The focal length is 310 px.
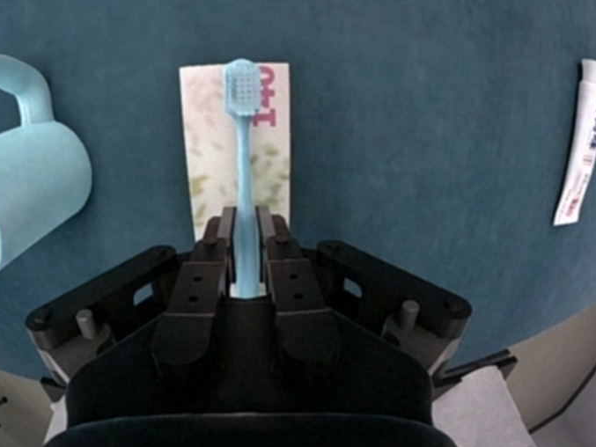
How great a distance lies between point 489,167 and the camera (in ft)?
0.786

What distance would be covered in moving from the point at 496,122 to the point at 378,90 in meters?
0.118

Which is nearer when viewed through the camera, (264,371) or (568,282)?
(264,371)

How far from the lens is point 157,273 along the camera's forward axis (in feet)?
0.315

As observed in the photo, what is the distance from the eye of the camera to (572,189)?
0.254 meters

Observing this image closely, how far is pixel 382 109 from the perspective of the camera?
20.5 centimetres

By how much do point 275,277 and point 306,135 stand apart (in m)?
0.140

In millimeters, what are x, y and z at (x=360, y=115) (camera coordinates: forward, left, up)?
(204, -44, 72)

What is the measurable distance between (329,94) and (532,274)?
329mm

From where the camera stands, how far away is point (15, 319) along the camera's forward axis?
0.232m

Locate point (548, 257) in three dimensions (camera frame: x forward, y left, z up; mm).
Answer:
(308, -314, -49)

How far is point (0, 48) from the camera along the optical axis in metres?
0.131

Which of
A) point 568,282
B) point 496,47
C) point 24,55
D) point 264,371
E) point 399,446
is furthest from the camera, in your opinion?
point 568,282

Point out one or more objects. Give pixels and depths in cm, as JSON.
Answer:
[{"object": "white toothpaste tube", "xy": [584, 141], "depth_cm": 22.6}, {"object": "light blue cup", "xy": [26, 189], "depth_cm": 11.8}]

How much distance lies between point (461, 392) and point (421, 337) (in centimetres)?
38.7

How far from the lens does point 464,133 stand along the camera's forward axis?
0.222 meters

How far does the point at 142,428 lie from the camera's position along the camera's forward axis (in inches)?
0.97

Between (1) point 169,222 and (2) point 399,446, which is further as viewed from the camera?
(1) point 169,222
